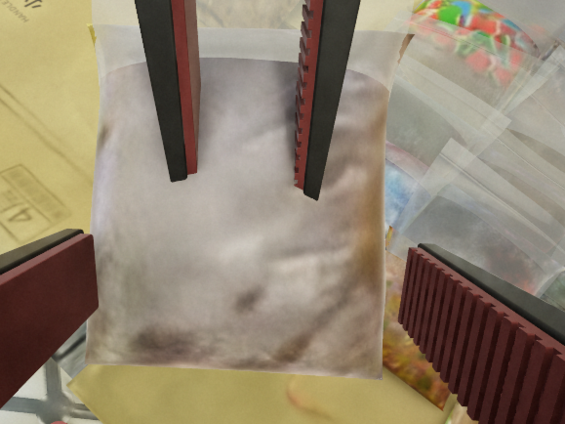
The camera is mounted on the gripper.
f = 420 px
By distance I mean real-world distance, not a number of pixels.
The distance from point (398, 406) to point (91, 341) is 28 cm.
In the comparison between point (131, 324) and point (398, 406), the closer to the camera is point (131, 324).
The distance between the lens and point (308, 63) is 11 cm.
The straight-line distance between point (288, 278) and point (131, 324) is 5 cm.
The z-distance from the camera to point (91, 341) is 14 cm.
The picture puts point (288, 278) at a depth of 13 cm.
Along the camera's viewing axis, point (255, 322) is 13 cm out.
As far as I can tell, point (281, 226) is 13 cm from the camera.
